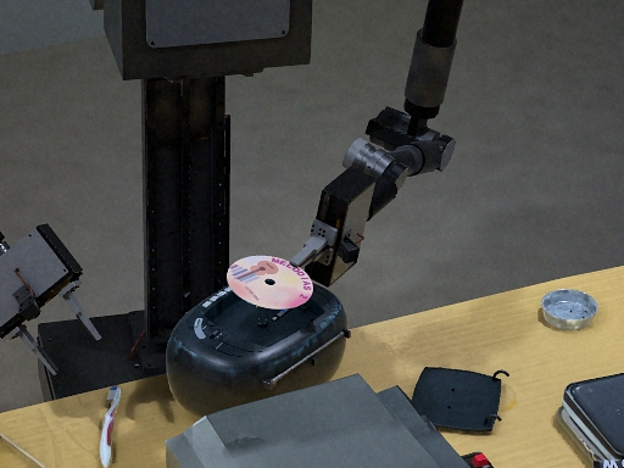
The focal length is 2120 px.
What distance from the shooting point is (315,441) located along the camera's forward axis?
2698 millimetres

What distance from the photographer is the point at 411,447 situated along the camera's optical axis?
8.857 feet

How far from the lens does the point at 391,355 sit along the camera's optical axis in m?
3.24

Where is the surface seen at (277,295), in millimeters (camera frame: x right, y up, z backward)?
(-47, -84, -2900)

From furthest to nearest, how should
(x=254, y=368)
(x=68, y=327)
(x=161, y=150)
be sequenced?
(x=68, y=327)
(x=161, y=150)
(x=254, y=368)

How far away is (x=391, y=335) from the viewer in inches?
129.35

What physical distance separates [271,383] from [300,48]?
1.939 ft

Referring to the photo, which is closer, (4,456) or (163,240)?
(4,456)

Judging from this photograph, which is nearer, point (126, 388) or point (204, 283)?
point (126, 388)

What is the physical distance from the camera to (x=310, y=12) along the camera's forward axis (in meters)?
3.28

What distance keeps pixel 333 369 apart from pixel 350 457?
0.46m

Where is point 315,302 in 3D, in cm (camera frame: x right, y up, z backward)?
(0.4, -10.1, -311.5)

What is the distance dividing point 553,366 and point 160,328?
904mm

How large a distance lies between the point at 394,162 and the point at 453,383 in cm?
34.3

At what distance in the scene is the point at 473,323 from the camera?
332.1cm

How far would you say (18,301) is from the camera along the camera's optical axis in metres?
2.94

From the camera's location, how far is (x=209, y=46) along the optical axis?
3.27m
